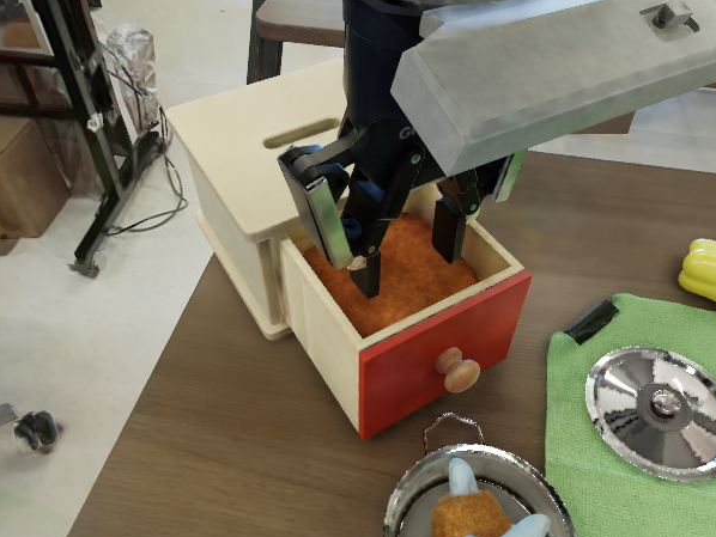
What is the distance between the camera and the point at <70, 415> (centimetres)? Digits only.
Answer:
118.1
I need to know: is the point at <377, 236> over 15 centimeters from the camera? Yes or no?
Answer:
yes
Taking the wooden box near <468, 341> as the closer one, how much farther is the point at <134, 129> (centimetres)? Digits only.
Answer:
144.6
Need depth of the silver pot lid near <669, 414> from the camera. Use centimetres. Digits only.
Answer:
38.9
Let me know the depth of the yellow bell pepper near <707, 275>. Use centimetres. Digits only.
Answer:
44.4
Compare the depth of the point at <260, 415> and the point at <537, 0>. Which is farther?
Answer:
point at <260, 415>
